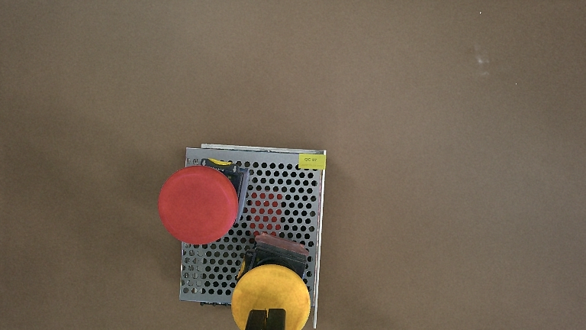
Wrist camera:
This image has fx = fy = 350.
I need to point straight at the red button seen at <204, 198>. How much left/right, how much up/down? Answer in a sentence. You'd go 1.3 inches left and 2.3 inches up.
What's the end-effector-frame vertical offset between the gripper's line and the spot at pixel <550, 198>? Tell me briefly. About 1.6 inches up.
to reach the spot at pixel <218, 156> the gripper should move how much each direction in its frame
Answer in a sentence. Shift 1.6 inches left, 3.0 inches up and 3.7 inches forward.
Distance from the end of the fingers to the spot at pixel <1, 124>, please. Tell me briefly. 11.0 inches away.
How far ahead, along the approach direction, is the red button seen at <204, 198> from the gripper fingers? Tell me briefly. About 0.6 inches along the axis.
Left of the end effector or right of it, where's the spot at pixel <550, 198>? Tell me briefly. Right, that's it.
